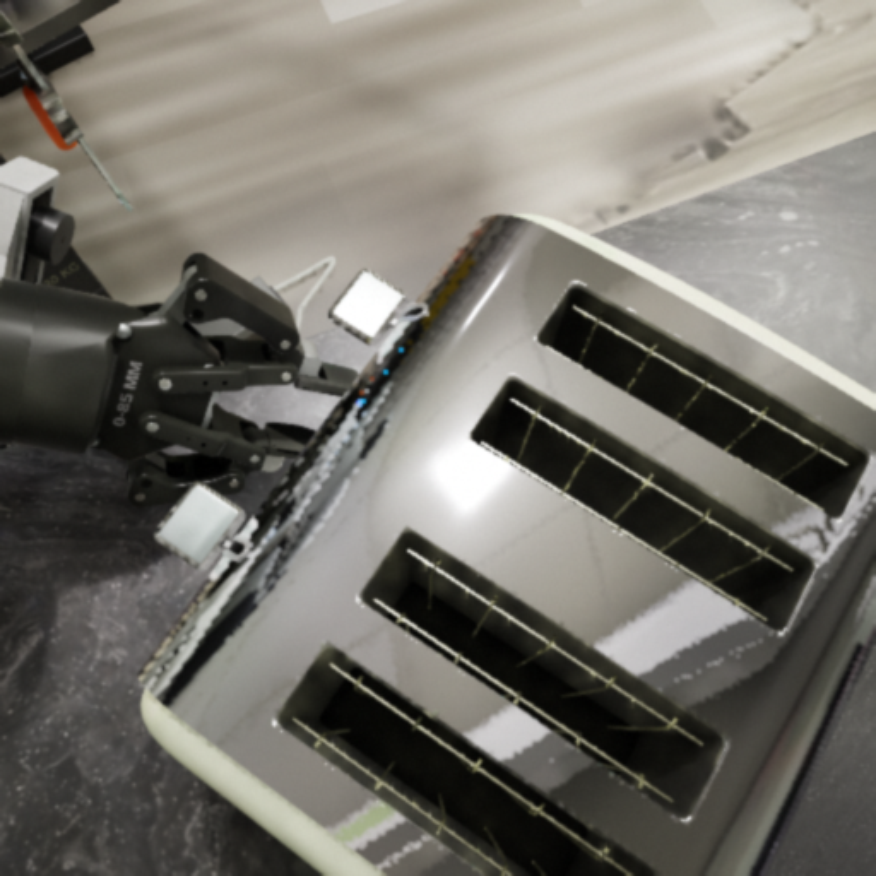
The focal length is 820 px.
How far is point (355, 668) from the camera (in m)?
0.393
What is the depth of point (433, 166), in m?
1.541
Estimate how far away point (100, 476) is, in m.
0.484
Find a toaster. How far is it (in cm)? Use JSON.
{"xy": [562, 462], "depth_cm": 36.5}
